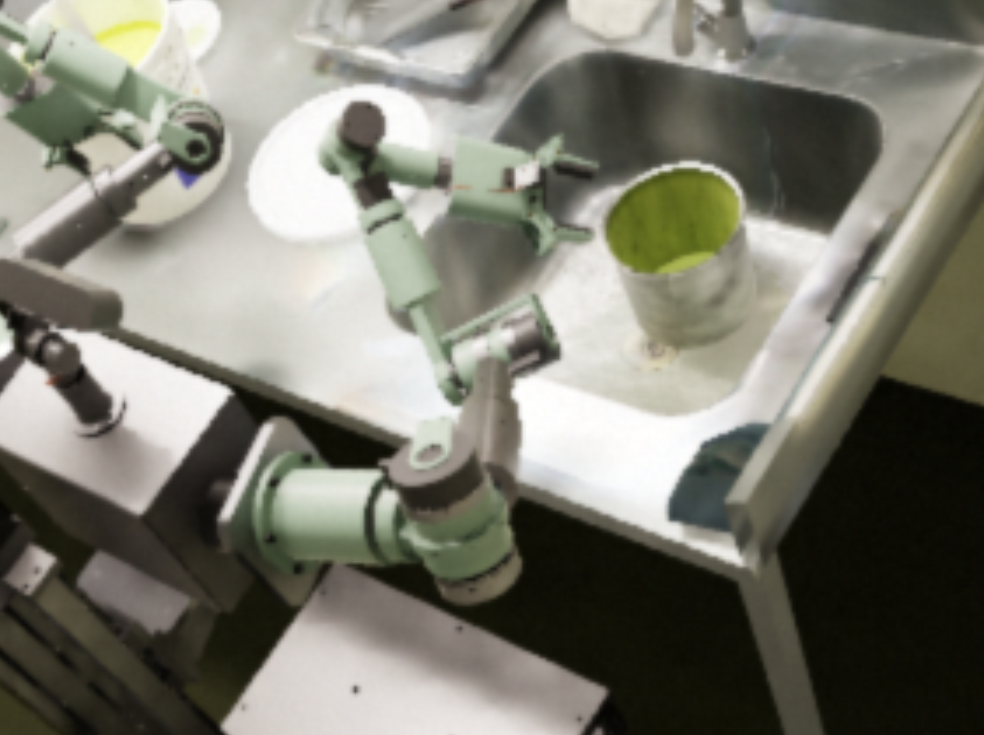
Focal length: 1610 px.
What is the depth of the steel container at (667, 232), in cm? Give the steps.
Real size ≈ 25.3 cm
Edges: (665, 164), (688, 349)
Size in pixels = √((688 − 665)² + (349 − 164)²) = 186 px
Depth = focal length × real size ÷ size in pixels = 1610 × 25.3 ÷ 186 = 219.0 cm
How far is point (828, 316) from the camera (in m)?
1.87
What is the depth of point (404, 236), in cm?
186.0
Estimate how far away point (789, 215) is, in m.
2.27
